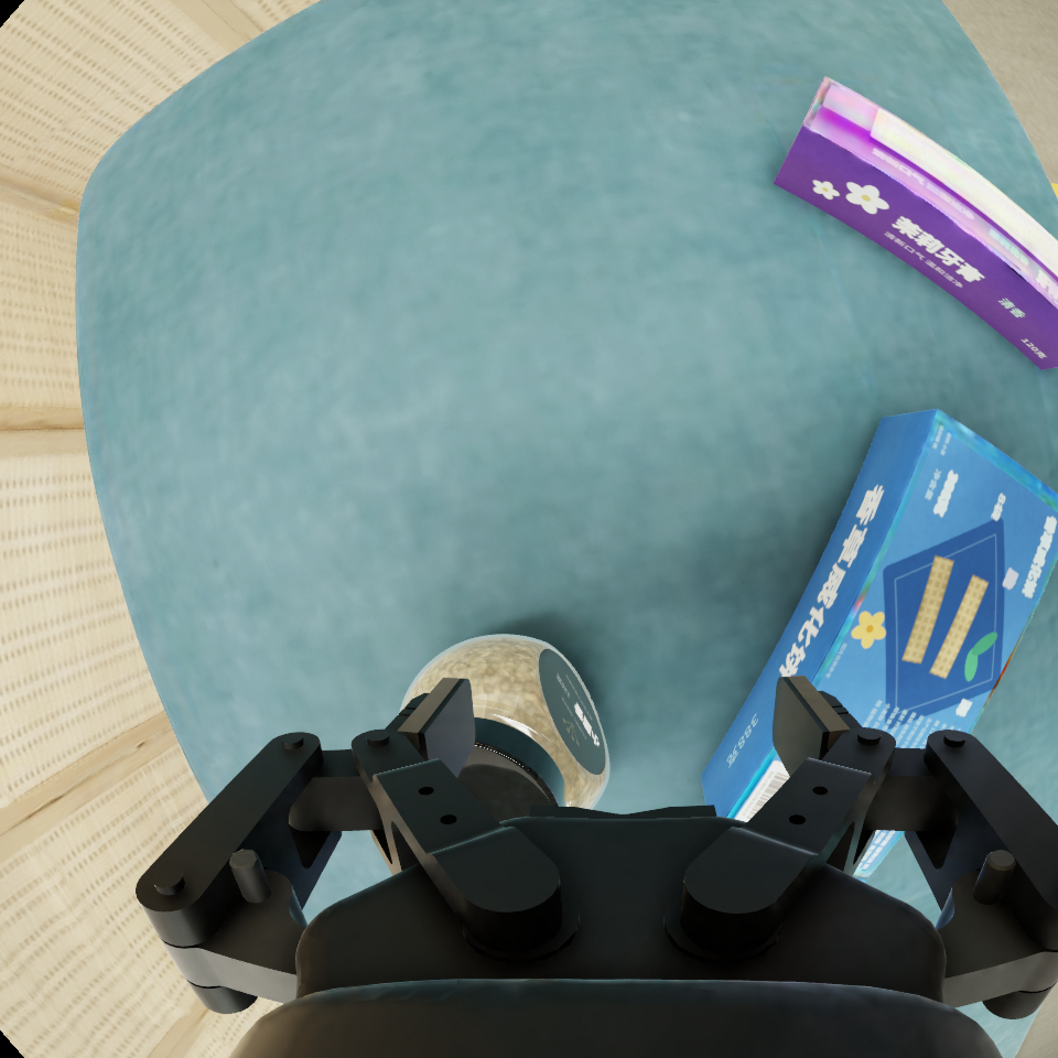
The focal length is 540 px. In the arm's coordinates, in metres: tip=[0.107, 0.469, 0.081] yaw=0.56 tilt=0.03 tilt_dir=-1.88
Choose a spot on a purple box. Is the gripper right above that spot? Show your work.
Purple box: at (848, 166)
Spot straight below the gripper: (628, 604)
Error right in the picture ≈ 0.103 m
Error up in the picture ≈ 0.203 m
Picture right, in the arm's axes = (cos(yaw), sin(yaw)) = (cos(0.56), sin(0.56)) = (0.847, 0.531)
Picture up, in the arm's axes = (-sin(yaw), cos(yaw)) = (-0.531, 0.847)
Move = error right × picture right + error up × picture up = 0.103 × (0.847, 0.531) + 0.203 × (-0.531, 0.847) = (-0.021, 0.227) m
New position = tip + move = (0.107, 0.469) + (-0.021, 0.227) = (0.086, 0.696) m
Distance to move = √((-0.021)² + 0.227²) = 0.228 m
Lined up (within 0.02 m)? 0.228 ≥ 0.02, so no
